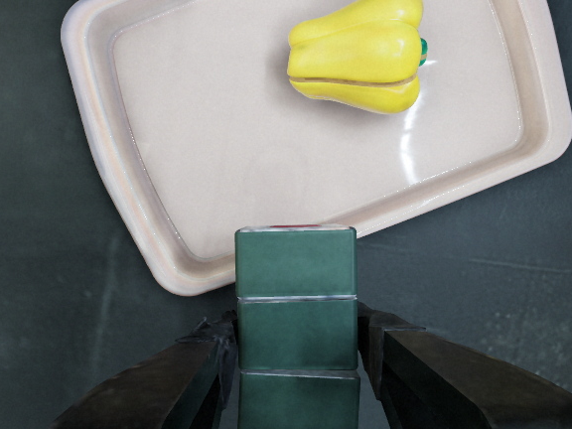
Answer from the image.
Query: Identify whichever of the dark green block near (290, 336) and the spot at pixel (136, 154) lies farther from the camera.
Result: The spot at pixel (136, 154).
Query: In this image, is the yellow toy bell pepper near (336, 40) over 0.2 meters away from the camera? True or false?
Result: False.
